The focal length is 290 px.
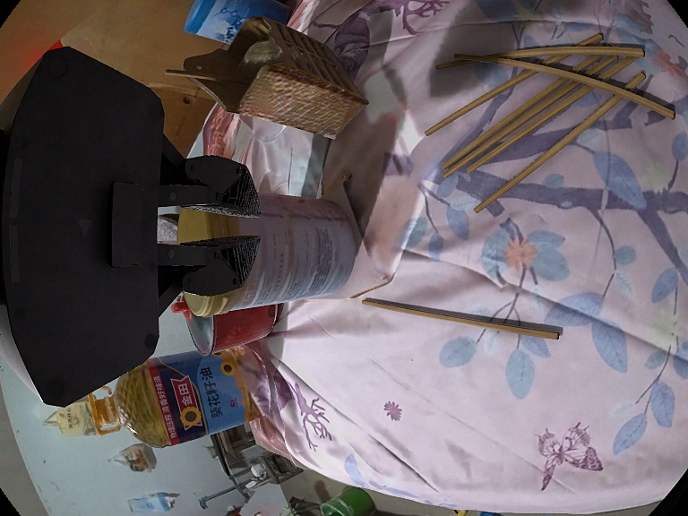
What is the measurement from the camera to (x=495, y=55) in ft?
0.613

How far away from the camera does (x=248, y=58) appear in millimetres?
251

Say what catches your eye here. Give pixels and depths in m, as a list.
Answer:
- brown wooden chopstick holder (291, 96): 0.257 m
- tan bamboo chopstick (543, 333): 0.183 m
- large yellow oil bottle (204, 407): 0.387 m

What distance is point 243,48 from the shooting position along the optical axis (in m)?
0.287

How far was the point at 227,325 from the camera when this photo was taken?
1.216 feet

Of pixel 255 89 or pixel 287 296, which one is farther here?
pixel 287 296

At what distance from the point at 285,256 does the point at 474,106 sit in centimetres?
22.4

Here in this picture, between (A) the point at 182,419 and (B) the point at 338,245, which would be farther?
(A) the point at 182,419

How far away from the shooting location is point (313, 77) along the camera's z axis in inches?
9.55

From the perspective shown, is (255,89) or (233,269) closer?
(233,269)

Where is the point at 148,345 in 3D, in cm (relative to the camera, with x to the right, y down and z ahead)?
(-5.7, 2.5, 6.7)

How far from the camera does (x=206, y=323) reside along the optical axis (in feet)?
1.183

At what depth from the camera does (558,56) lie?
149 millimetres

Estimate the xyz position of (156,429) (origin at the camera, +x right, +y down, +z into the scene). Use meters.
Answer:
(-0.294, 0.268, 0.321)

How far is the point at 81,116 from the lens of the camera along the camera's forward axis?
3.8cm

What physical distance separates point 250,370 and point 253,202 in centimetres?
39.2

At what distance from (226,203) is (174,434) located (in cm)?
43.3

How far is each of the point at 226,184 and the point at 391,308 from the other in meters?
0.212
